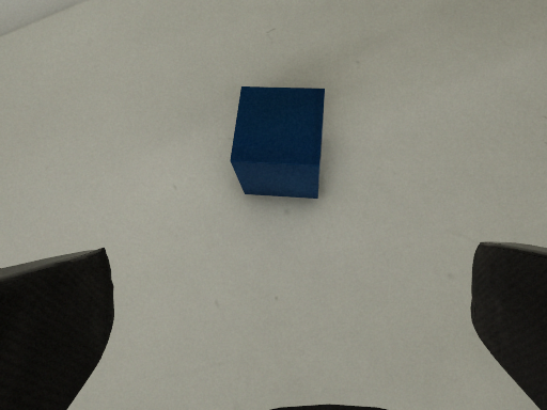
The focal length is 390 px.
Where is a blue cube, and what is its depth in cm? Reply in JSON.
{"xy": [277, 145], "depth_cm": 21.4}
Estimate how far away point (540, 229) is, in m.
0.235
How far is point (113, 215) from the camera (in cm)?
26.5
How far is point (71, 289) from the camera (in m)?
0.078
